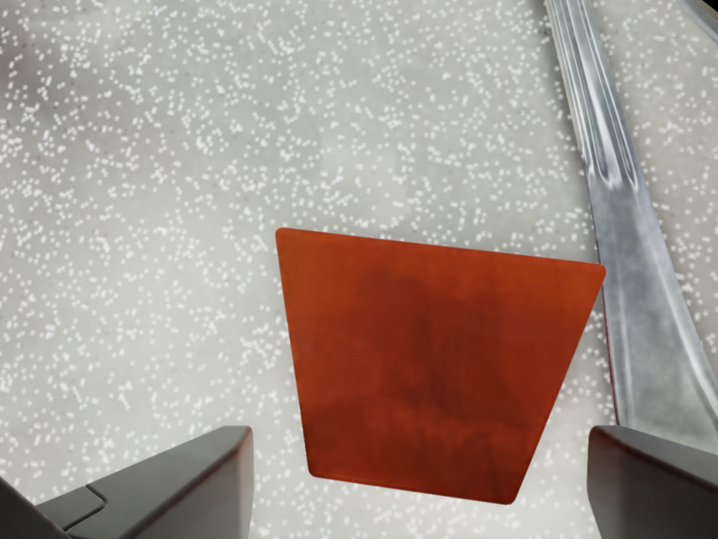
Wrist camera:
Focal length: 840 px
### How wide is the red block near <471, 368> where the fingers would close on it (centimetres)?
Close to 3 centimetres.

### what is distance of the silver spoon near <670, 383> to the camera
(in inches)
Around 5 inches.

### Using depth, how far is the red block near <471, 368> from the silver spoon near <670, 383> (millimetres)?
approx 50 millimetres

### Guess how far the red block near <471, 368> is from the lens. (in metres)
About 0.11 metres from the camera.

